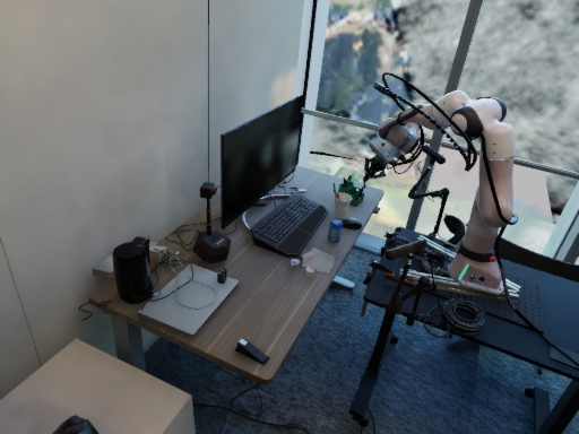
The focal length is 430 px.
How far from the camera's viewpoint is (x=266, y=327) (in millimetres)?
1494

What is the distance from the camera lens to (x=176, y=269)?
1.708 metres

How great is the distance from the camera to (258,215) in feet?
6.936

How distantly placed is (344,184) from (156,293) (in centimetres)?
117.8

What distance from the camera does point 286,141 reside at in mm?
2143

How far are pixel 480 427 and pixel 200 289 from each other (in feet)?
5.038

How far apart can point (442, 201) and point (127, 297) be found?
1428 millimetres

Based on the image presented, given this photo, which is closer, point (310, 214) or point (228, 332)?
point (228, 332)

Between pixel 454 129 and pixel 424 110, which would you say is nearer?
pixel 454 129

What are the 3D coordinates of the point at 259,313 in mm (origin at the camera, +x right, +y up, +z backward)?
(-108, -348, -1546)

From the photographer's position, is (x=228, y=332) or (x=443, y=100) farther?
(x=443, y=100)

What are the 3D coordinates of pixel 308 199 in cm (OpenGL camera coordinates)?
(9.6, 9.1, -222.2)

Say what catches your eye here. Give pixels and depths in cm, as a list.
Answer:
- flat grey slab [161,309]: 149.3 cm
- black keyboard [287,223]: 199.4 cm
- blue bottle [335,225]: 192.0 cm
- black monitor [266,135]: 191.6 cm
- black hexagonal stand [208,250]: 170.1 cm

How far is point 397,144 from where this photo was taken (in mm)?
1853

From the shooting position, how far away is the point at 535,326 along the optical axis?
1606 millimetres

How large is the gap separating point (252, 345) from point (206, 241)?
1.656ft

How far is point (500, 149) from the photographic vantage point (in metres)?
1.455

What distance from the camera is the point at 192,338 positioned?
142.0cm
